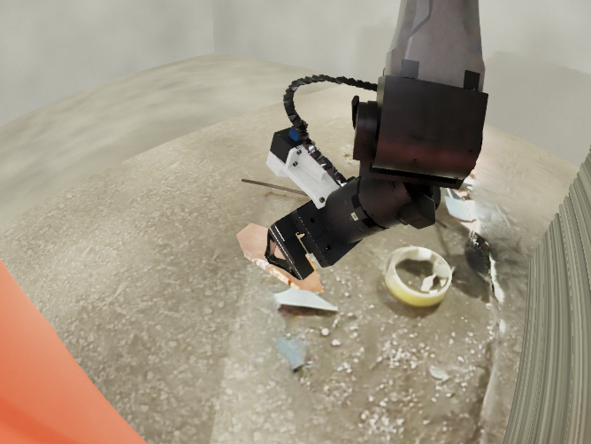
1. distance from camera to the tape roll @ (410,253) (inches)?
16.8 inches
2. distance from camera to the spot at pixel (402,181) (inches)?
9.1 inches
3. distance from camera to the spot at pixel (92,441) (inches)?
4.2 inches
4. distance from camera to the spot at pixel (428,183) (inches)?
8.9 inches
5. distance from camera to the spot at pixel (364,189) (inches)?
10.6 inches
6. distance from camera to the spot at pixel (48,439) (inches)?
2.8 inches
7. Which one is more distant from the lens: the spot at pixel (441,93) or the spot at pixel (28,410)?
the spot at pixel (441,93)
